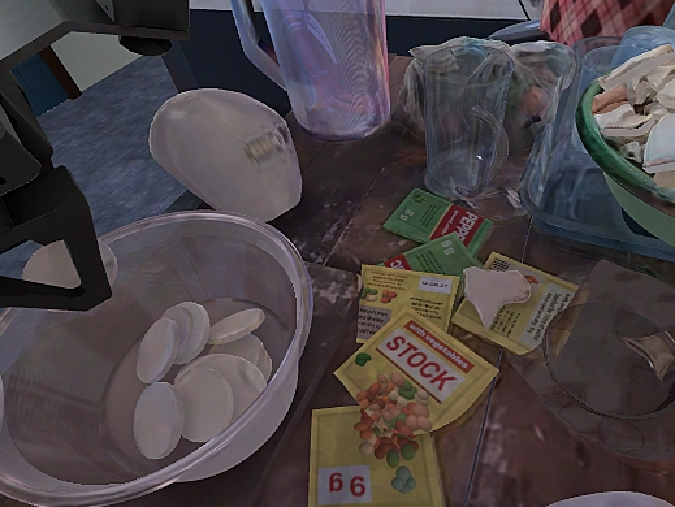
[INFO] line length the yellow sachet at 402,286 to the red lid plastic jug at 333,60: 10 in
[INFO] line length the surface at 105,278 to the clear cup at 454,148: 11 in
[INFO] line length the surface at 349,286 to the surface at 187,389: 6 in
[INFO] line length the surface at 653,364 to the surface at 420,85: 15 in
[INFO] line length the surface at 415,337 to the surface at 645,181: 7 in
[INFO] distance camera to the surface at 415,337: 11 in
[INFO] the red lid plastic jug at 333,60 z-depth: 17 in
